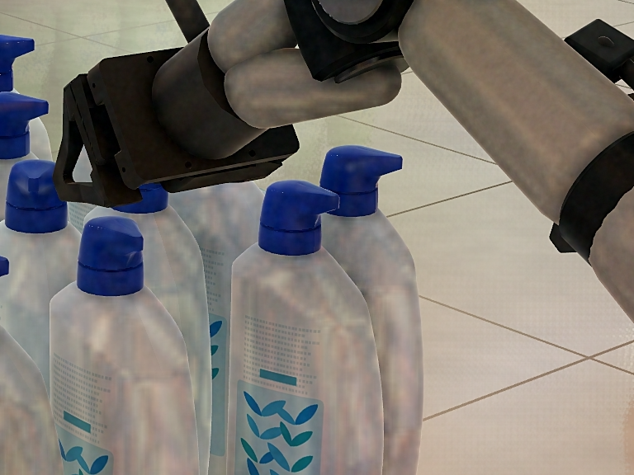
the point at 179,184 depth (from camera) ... 118 centimeters.
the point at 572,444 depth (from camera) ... 299 centimeters.
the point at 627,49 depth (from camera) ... 163 centimeters.
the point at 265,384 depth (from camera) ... 137 centimeters.
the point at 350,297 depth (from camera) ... 137 centimeters.
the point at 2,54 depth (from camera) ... 164 centimeters.
